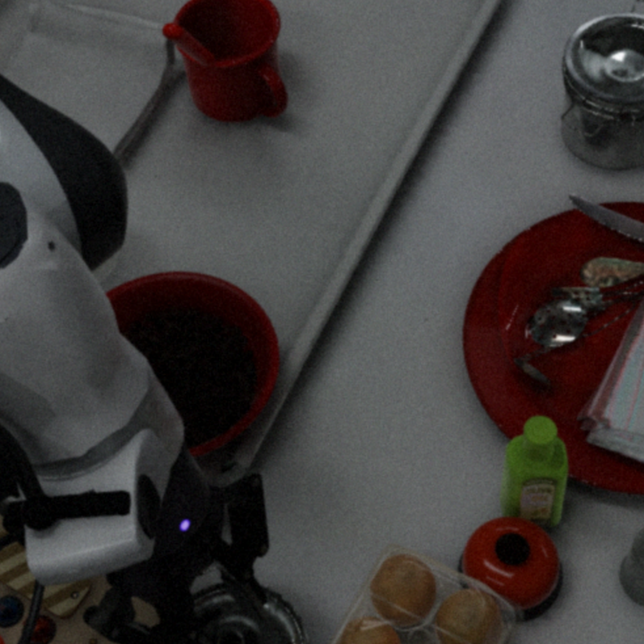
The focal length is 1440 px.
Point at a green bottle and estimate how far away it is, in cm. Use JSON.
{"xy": [527, 470], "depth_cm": 94.4}
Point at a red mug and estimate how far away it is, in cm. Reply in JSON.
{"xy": [245, 40], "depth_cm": 126.6}
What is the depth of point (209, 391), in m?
1.063
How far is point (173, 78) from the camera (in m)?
1.269
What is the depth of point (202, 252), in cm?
116.8
